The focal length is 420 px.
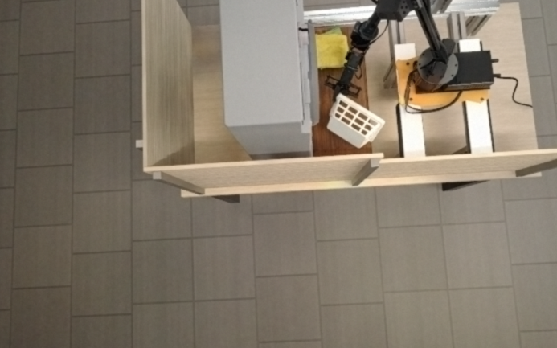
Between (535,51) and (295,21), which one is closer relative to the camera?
(295,21)

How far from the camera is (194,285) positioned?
2.052 metres

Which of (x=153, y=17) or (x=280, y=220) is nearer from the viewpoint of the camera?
(x=153, y=17)

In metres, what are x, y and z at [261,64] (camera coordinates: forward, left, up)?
(0.764, 0.030, 0.199)

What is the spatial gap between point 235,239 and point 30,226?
1050mm

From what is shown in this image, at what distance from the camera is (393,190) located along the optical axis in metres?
2.046

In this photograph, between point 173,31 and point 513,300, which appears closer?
point 173,31

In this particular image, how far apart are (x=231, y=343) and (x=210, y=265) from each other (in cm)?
38.3

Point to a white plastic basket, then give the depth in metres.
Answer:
(349, 130), 1.117 metres

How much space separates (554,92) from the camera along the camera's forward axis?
80.87 inches

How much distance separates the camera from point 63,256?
83.36 inches

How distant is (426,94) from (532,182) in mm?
1242

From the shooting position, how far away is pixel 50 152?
2.195 metres

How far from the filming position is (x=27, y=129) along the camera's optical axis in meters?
2.221

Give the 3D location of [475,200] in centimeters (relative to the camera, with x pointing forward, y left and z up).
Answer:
(201.2, -95.5, -12.9)

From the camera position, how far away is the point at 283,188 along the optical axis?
134.5cm

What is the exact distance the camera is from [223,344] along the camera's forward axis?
200.6 cm

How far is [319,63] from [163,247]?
51.08 inches
